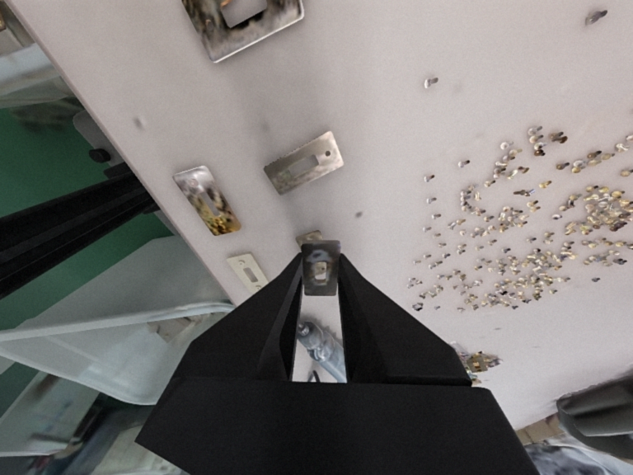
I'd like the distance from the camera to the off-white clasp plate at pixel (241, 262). around 153 millimetres
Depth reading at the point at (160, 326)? around 892 millimetres
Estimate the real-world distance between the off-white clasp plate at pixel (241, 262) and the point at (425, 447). around 147 millimetres
